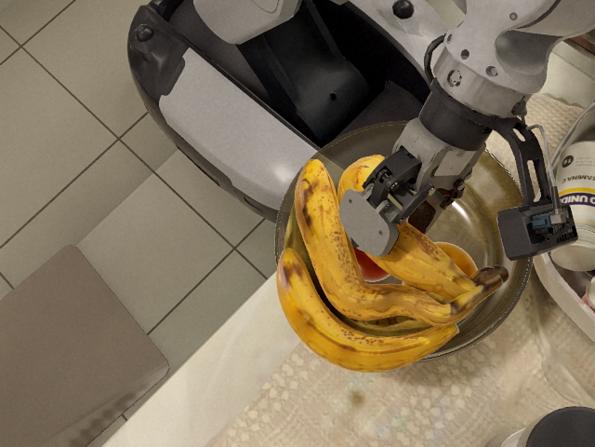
**Question:** So how far away from us is the spot at pixel (43, 442) in this picture?
**Answer:** about 1656 mm

**Question:** Depth to the spot at pixel (553, 399), please.
**Answer:** about 677 mm

**Question:** I'm wondering how far the spot at pixel (507, 409) is from the spot at pixel (275, 388).
**Answer:** about 229 mm

**Question:** Now find how far the spot at pixel (16, 242) is from the spot at pixel (43, 442).
**Answer:** about 529 mm

**Question:** Please estimate how far the spot at pixel (348, 438) lies from the spot at pixel (557, 138).
**Answer:** about 393 mm

**Question:** Compute the depth of the spot at pixel (16, 242) in camera coordinates.
**Answer:** about 1861 mm

**Question:** Give the depth of the spot at pixel (348, 438) relative to the camera.
**Answer:** about 691 mm

